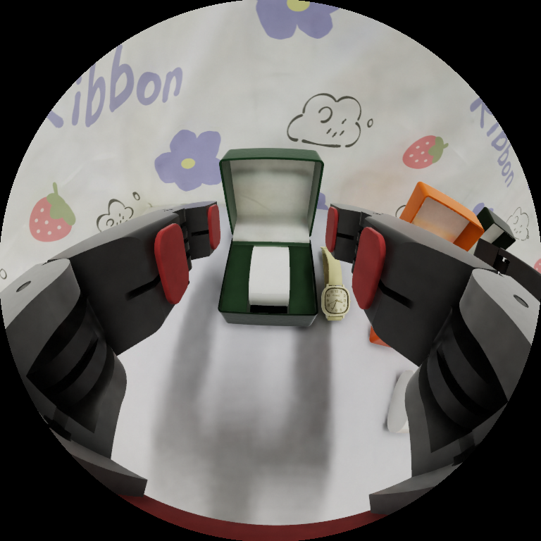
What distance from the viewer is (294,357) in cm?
18.6

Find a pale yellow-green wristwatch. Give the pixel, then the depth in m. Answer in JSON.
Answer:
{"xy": [340, 305], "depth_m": 0.200}

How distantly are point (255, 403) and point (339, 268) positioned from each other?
17.9 cm

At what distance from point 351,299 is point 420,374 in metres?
0.195

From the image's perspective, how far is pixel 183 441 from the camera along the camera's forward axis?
126 millimetres

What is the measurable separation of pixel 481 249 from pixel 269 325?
0.306 metres

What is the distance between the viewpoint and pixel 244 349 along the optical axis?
19.1 centimetres

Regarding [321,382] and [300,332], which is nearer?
[321,382]

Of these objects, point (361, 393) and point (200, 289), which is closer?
point (361, 393)

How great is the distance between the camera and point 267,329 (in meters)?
0.204

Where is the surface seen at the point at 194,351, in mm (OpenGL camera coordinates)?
(-87, -92, -188)

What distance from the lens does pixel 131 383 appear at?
156 mm

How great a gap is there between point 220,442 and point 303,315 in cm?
16.4

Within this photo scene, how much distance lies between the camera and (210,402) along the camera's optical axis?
15.6cm

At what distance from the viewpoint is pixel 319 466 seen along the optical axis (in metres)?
0.112

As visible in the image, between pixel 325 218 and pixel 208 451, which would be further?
pixel 325 218

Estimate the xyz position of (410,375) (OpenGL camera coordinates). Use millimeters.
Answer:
(151, -113, -140)

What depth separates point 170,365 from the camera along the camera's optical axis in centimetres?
17.6
